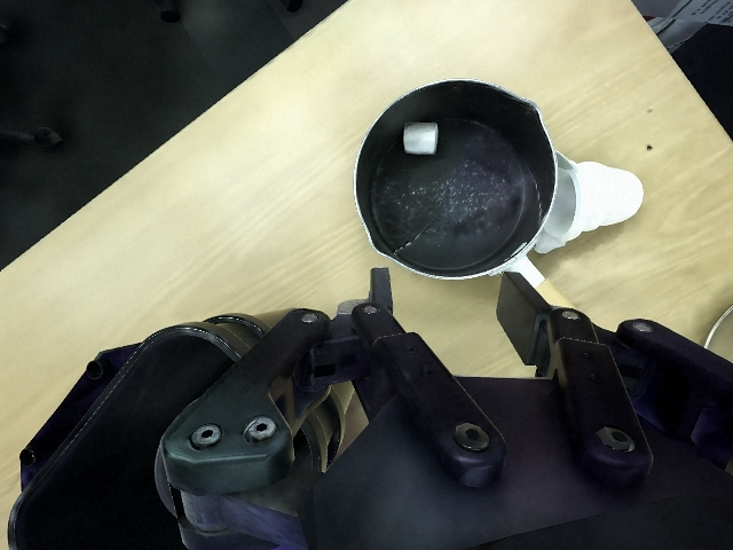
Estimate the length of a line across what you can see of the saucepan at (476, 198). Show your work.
True size ≈ 16.6 cm
Endpoints: (358, 214), (556, 188)
Size in the image = √((556 − 358)² + (214 − 188)²) = 200 px
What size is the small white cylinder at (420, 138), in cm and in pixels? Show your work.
True size ≈ 3.2 cm
Endpoints: (403, 138), (437, 138)
Size in the image = 437 − 403 = 34 px
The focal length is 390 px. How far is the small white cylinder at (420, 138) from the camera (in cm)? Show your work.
Distance from the camera = focal length × true size ÷ size in the image = 390 × 3.2 ÷ 34 = 36.7 cm
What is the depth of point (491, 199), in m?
0.389
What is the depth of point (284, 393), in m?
0.097
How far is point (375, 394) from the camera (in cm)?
10.4
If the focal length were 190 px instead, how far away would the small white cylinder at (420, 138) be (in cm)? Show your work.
Distance from the camera = focal length × true size ÷ size in the image = 190 × 3.2 ÷ 34 = 17.9 cm
